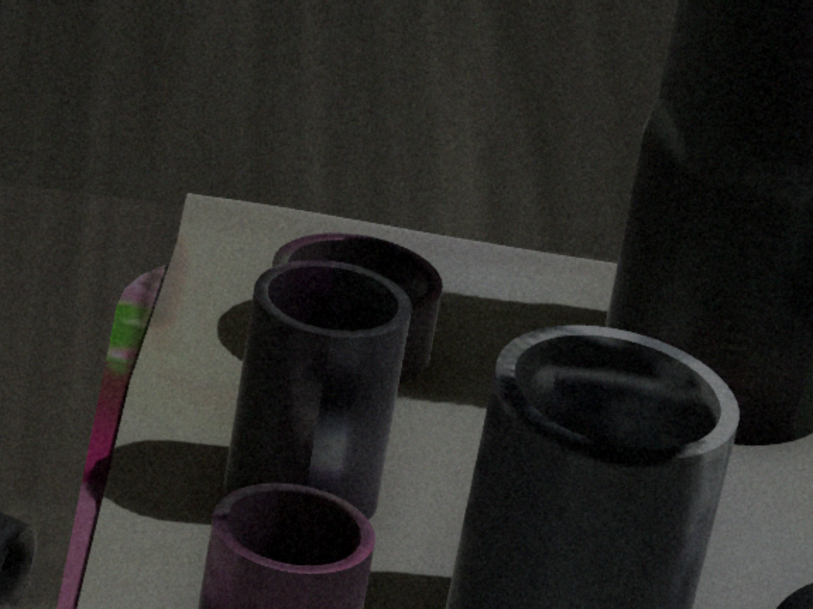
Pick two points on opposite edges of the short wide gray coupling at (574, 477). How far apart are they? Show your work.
Physical size: about 3.4 cm
Edge pixels: (477, 457), (718, 507)
Size in the image = sqrt((718 - 477)^2 + (507 - 457)^2) = 246 px
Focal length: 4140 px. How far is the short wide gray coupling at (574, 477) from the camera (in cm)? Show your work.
Depth = focal length * physical size / size in the image = 4140 * 3.4 / 246 = 57.2 cm
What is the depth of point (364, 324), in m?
0.615
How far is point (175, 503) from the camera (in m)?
0.611
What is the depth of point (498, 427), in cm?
56.9
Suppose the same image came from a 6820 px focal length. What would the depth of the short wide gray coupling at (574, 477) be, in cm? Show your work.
Depth = focal length * physical size / size in the image = 6820 * 3.4 / 246 = 94.3 cm
